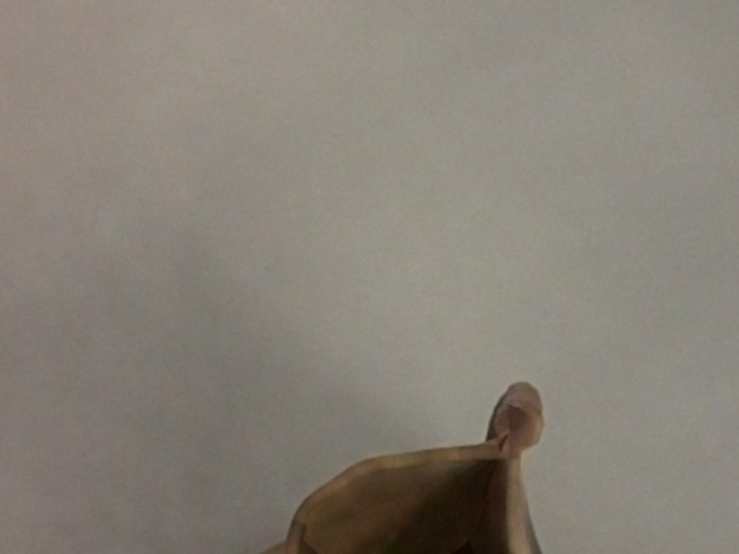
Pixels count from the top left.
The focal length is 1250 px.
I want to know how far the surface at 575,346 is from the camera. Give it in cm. 44.4 cm from the camera.
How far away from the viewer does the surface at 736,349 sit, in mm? Around 443 mm.
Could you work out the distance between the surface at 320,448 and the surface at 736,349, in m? About 0.152 m.
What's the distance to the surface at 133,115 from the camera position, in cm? That's 46.7 cm.
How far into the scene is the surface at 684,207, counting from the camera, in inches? Roughly 18.0 in from the viewpoint.
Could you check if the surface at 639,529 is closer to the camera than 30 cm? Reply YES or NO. NO
